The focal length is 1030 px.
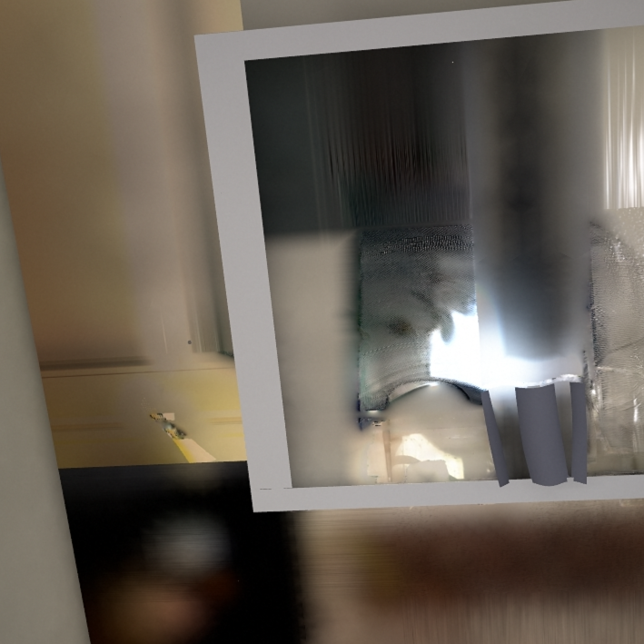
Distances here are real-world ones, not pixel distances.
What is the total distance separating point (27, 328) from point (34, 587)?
0.634m

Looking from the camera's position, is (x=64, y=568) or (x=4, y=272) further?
(x=64, y=568)

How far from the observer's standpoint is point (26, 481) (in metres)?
2.513

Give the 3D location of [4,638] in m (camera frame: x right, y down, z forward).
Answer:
(-0.719, 0.717, 2.350)

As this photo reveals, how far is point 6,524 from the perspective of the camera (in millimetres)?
2391

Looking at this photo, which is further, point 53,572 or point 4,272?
point 53,572

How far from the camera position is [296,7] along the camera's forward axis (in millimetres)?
2147

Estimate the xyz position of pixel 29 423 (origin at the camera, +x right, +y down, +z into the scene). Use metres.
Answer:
(-0.720, 0.250, 2.547)

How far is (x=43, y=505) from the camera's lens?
260.2 cm

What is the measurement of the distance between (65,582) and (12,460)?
46.0 centimetres

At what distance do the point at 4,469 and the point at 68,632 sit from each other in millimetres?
581

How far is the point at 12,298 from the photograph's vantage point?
248.8 centimetres

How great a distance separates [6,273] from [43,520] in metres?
0.630

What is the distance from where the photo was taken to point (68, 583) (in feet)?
8.983

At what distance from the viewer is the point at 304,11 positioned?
2148 mm

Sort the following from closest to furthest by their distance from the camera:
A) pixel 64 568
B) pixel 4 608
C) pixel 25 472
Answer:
pixel 4 608 → pixel 25 472 → pixel 64 568

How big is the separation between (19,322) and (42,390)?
0.209 m

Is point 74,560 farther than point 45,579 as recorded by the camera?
Yes

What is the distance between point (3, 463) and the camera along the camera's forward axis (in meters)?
2.390

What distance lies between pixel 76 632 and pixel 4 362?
2.688 ft

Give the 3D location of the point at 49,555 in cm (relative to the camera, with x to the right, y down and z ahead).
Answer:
(-69.1, 59.2, 262.4)

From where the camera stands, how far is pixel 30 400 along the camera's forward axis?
8.400 ft

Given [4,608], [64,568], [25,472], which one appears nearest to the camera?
[4,608]
